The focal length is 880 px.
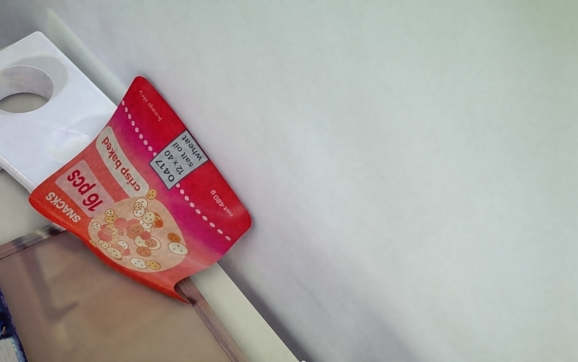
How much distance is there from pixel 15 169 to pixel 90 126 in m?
0.122

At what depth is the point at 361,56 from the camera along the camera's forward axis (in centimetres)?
76.2

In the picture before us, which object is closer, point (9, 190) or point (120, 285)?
point (120, 285)

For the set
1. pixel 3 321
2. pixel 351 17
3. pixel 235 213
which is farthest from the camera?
pixel 235 213

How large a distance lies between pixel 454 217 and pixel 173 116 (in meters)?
0.488

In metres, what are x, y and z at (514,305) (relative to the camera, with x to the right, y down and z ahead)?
(0.188, 0.104, 0.737)

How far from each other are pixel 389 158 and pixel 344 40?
0.112 meters

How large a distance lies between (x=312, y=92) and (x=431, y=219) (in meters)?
0.173

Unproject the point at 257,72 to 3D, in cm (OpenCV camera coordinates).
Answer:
(-3.3, -11.2, 92.0)

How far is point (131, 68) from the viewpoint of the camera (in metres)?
1.193

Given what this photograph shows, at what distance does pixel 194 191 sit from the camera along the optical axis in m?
1.094

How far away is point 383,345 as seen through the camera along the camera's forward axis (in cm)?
95.0

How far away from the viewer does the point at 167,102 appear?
3.748 ft

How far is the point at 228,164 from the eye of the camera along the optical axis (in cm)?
107.3

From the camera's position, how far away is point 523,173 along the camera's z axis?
660 mm

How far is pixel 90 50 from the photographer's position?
1289 millimetres

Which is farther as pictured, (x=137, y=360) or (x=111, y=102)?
(x=111, y=102)
